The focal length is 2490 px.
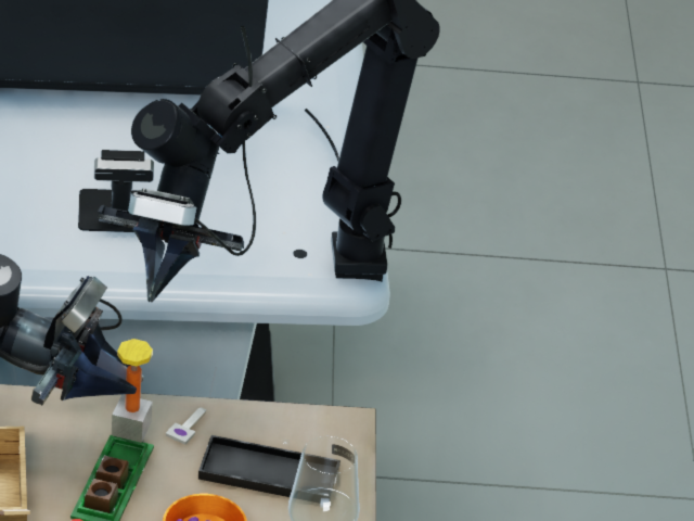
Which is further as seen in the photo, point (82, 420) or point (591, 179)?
point (591, 179)

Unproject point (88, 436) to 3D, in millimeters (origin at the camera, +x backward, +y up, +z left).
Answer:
(-2938, -208, 305)

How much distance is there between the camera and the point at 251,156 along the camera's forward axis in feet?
11.16

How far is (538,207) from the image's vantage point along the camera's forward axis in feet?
15.16

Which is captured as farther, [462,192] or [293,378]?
[462,192]

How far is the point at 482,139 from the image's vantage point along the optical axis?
15.677ft

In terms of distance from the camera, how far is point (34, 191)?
129.95 inches

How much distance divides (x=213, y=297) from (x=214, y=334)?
22.1 cm

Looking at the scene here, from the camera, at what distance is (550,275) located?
4.47m

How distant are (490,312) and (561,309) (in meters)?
0.13

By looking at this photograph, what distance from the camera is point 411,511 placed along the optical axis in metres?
3.96

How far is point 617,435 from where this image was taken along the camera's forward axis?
163.10 inches

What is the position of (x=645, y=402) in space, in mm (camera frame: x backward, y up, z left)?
(-4216, -239, -506)

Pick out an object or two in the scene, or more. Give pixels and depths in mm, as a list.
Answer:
- white tag (177, 430): 2952 mm
- block (101, 499): 2820 mm
- black rectangular container (226, 454): 2928 mm
- stemmed glass (324, 488): 2608 mm

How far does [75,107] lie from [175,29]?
7.38 inches

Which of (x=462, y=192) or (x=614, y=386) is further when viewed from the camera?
(x=462, y=192)

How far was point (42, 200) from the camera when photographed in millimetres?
3288

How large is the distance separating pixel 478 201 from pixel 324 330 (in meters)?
0.49
